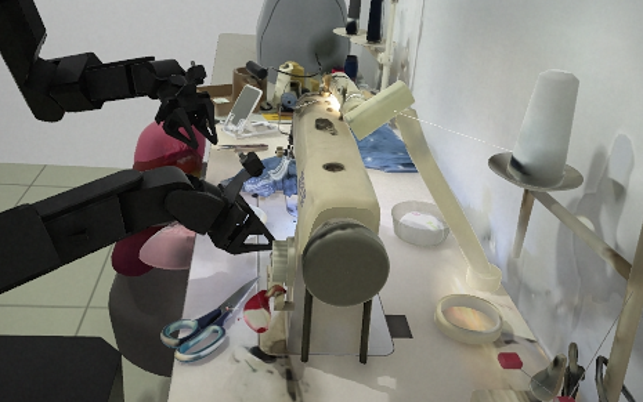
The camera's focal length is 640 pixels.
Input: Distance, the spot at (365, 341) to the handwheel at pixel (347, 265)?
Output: 145 mm
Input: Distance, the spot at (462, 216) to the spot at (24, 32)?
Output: 873 mm
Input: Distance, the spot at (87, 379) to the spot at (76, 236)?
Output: 771 mm
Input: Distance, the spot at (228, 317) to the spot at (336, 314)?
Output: 156 mm
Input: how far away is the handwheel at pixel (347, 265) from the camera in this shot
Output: 700 mm
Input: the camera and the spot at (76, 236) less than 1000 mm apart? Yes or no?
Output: yes
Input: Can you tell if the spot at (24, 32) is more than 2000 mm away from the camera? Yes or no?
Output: no
